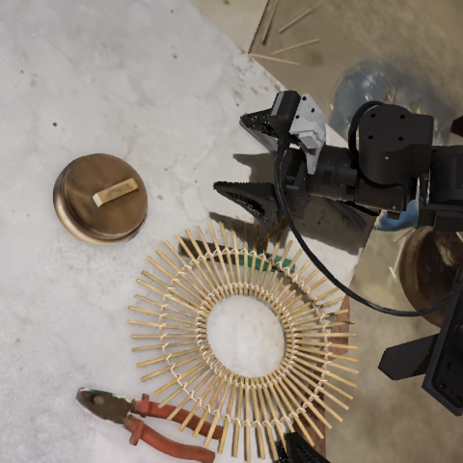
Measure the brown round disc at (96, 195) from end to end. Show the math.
Physical span ≈ 11.6 cm
Opposite edges: (66, 166), (134, 233)
Span in the image = sqrt((134 - 66)^2 + (233 - 166)^2) = 95 px
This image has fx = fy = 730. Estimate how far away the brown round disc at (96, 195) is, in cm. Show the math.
Depth = focal length * physical span / span in the image = 730 * 11.6 / 95 = 89.1 cm
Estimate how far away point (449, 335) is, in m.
1.17
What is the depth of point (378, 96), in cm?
145.6
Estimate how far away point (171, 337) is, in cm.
89.5
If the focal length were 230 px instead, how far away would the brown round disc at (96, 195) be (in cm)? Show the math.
Depth = focal length * physical span / span in the image = 230 * 11.6 / 95 = 28.1 cm
